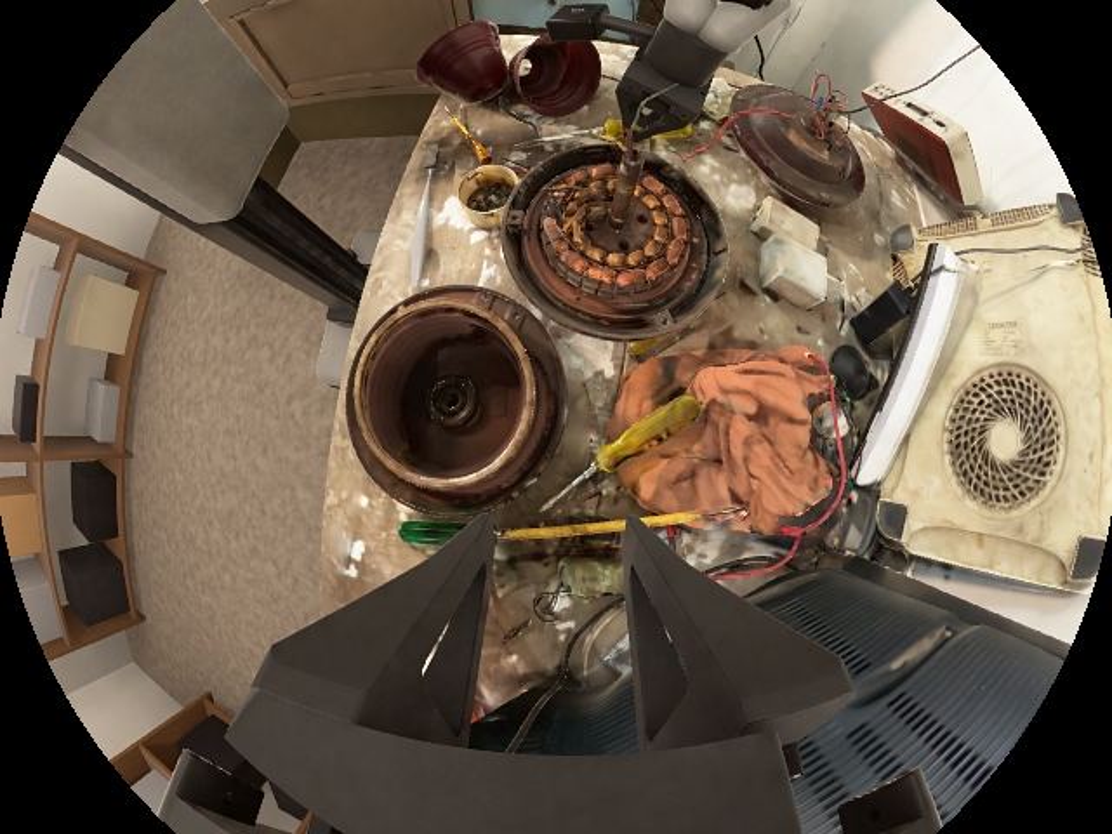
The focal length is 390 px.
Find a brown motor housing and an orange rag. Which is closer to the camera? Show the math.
Brown motor housing: at (466, 450), depth ~ 33.7 cm
Orange rag: at (772, 464), depth ~ 27.6 cm
Depths: 27.6 < 33.7
Closer: orange rag
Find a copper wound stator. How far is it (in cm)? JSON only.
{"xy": [633, 219], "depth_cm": 28.9}
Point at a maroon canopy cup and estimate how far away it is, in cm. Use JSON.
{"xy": [553, 80], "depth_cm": 35.3}
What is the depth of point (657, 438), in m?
0.302
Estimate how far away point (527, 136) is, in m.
0.356
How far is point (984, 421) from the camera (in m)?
0.201
